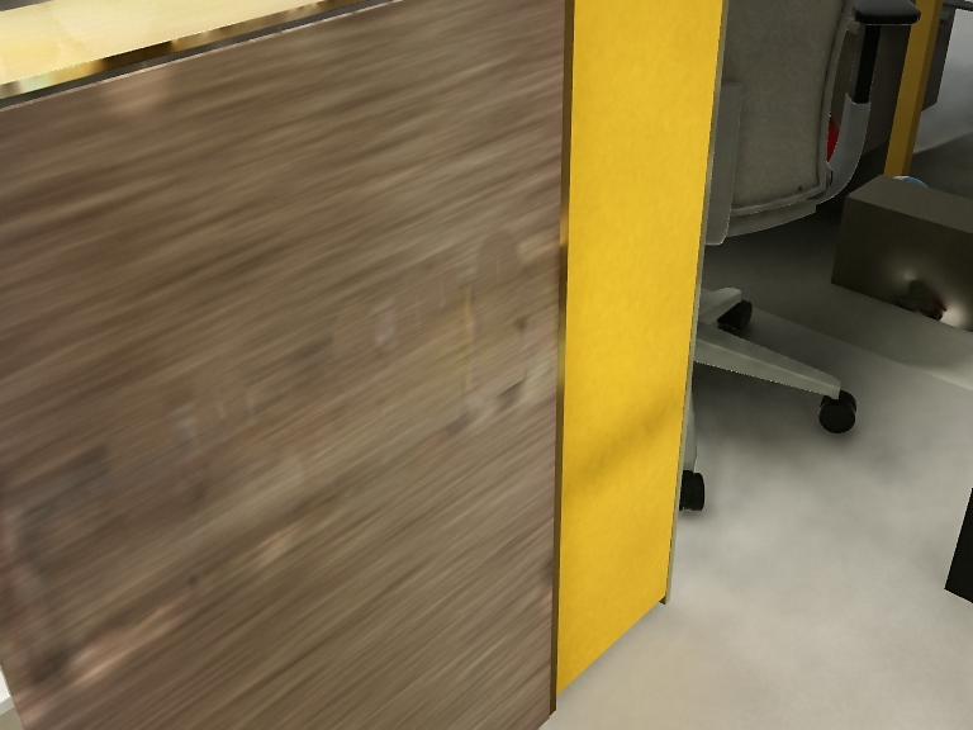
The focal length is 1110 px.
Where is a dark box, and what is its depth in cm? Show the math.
Position in the image: (914, 266)
Endpoints: (897, 306), (930, 187)
Apparent size = √((930 - 897)² + (306 - 187)²) = 123 px
True size ≈ 26.7 cm
Depth = focal length · true size / apparent size = 1110 · 26.7 / 123 = 241.0 cm
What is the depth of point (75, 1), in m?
0.798
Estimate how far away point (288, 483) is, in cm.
93.2
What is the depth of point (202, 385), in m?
0.824
